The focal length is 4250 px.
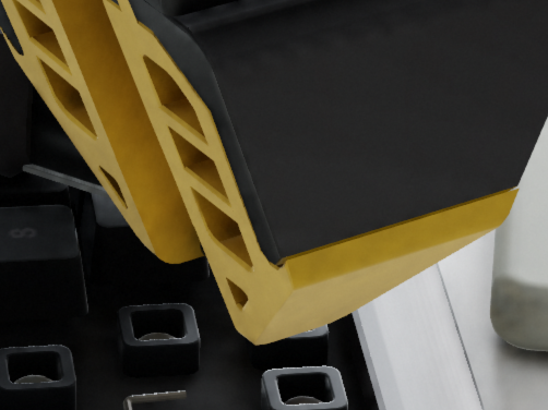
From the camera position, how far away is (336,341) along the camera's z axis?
0.634 m

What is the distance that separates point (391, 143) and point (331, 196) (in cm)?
1.0

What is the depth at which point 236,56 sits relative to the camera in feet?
1.644

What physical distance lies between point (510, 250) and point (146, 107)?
0.126 meters

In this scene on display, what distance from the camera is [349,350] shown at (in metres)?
0.632

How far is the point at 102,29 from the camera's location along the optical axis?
547 millimetres

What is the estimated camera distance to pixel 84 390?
2.039 ft

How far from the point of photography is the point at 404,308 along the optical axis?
24.97 inches

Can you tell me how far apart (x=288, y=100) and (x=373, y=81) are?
1.3cm

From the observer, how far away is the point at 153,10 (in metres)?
0.506

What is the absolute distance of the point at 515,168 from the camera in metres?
0.537

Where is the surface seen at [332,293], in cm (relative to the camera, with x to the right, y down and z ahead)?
(0.7, 1.1, 54.0)

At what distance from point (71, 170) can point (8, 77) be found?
17mm

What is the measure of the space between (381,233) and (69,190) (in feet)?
0.489

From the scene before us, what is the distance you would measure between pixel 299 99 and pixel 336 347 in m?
0.128

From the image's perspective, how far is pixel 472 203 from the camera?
1.756ft

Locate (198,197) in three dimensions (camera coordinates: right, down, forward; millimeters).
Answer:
(-10, -1, 538)

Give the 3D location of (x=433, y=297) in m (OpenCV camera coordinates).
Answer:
(0.024, 0.014, 0.643)
